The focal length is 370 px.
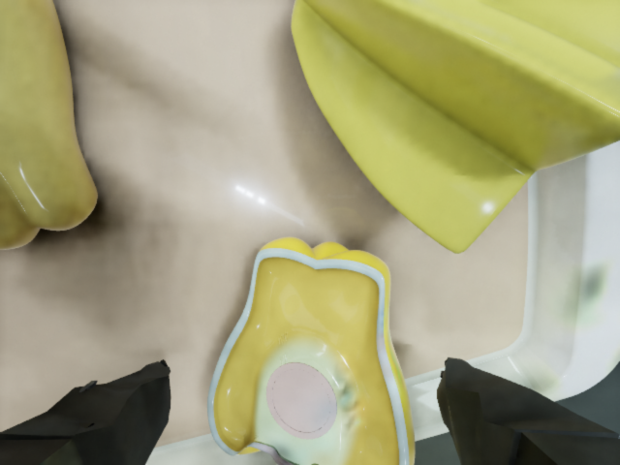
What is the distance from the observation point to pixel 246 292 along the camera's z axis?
96mm

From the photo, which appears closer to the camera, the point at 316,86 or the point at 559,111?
the point at 559,111

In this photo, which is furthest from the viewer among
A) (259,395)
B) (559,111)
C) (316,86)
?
(259,395)

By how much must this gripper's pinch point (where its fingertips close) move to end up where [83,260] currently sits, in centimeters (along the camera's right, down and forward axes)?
(-5.4, -2.6, 0.2)

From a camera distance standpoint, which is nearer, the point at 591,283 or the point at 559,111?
the point at 559,111

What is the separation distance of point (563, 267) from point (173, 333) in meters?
0.102

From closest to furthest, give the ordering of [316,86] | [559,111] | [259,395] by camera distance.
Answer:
[559,111] → [316,86] → [259,395]

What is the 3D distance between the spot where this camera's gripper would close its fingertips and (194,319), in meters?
0.032

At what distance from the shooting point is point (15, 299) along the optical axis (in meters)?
0.094

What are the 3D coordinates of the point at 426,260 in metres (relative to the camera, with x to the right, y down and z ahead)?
(0.030, 0.007, 0.095)

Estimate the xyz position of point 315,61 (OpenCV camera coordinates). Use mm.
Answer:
(1, -28, 60)

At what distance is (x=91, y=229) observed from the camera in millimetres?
87

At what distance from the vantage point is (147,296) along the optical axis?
9.5cm

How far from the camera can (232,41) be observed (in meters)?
0.074

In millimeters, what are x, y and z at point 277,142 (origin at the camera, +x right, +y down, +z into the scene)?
(-7, -20, 82)

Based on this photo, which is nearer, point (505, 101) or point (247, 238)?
point (505, 101)

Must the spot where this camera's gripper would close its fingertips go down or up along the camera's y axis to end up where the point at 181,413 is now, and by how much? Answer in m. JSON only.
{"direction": "down", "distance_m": 0.022}

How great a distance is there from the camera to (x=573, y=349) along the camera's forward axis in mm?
95

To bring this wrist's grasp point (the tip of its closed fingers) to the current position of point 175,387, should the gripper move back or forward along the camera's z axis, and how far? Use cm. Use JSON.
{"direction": "forward", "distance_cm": 1.8}

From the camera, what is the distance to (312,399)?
79 mm

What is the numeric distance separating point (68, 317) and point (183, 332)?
30 mm

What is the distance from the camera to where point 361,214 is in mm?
89

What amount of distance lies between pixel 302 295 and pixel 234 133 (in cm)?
3.9

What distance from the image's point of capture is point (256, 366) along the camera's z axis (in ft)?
0.290

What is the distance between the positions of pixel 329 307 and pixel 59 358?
0.079 metres
